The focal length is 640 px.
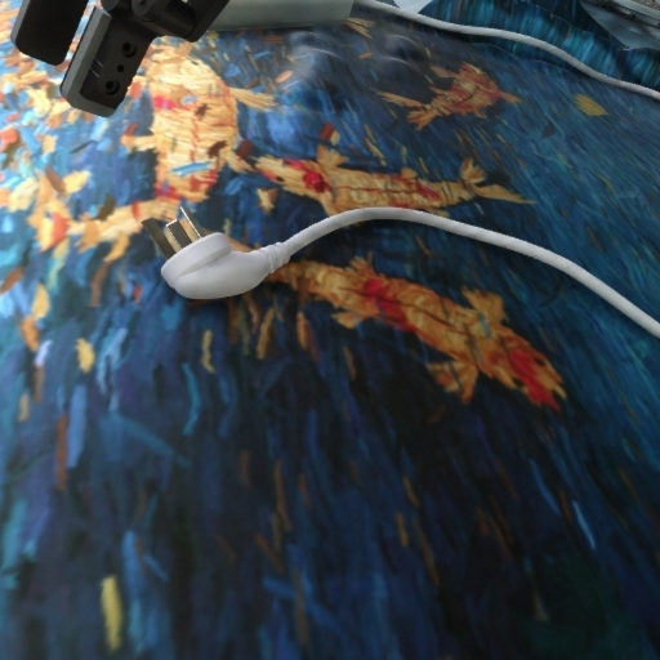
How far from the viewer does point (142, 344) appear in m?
0.26

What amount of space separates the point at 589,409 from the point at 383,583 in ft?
0.49

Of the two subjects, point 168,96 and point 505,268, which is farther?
point 168,96

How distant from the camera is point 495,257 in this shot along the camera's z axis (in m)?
0.38

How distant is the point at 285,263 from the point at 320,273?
18 mm

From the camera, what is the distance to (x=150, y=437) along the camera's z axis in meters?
0.23

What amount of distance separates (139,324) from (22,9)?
13.9 centimetres

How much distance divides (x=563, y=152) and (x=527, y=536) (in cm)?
38.9

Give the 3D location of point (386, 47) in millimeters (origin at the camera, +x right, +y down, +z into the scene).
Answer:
(53, -266, 598)

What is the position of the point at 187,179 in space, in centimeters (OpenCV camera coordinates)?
(-7.9, -8.3, 35.1)

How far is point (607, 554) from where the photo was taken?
24.8cm

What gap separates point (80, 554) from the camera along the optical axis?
0.19 meters

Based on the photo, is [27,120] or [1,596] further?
[27,120]

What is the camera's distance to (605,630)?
22.4cm

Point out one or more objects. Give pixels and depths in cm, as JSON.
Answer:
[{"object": "power cord plug", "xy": [226, 272], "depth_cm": 27.1}]

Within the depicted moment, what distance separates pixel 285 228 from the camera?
343 millimetres

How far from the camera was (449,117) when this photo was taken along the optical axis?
0.52 metres

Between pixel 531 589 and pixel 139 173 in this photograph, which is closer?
pixel 531 589
